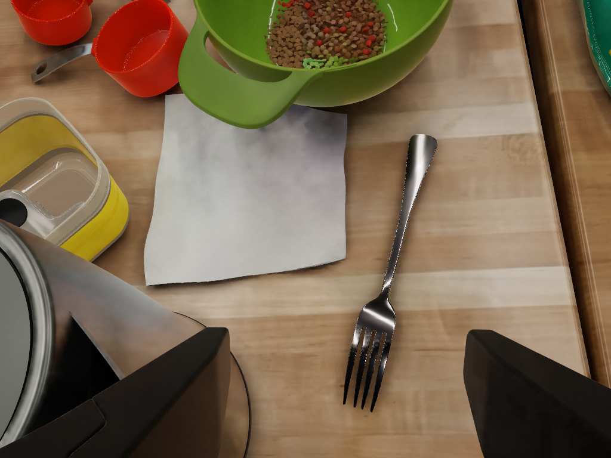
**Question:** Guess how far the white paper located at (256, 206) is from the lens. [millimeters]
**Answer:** 436 millimeters

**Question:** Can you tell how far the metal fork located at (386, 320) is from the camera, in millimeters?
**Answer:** 376 millimeters

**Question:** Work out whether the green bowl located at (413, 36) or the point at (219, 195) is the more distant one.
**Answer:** the point at (219, 195)

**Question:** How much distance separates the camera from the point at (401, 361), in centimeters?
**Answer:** 38.3 centimeters

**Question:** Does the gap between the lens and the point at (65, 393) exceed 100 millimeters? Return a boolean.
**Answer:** true

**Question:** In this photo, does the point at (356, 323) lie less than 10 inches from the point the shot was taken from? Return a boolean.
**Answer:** false

